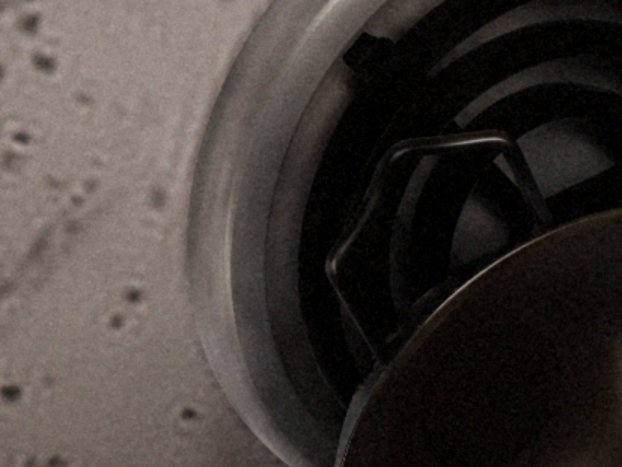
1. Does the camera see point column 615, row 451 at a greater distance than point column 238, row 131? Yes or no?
Yes
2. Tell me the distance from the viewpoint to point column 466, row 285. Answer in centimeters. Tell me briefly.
17.5cm, roughly.
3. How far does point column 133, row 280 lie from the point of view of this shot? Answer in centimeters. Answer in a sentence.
It's about 20.8cm away.
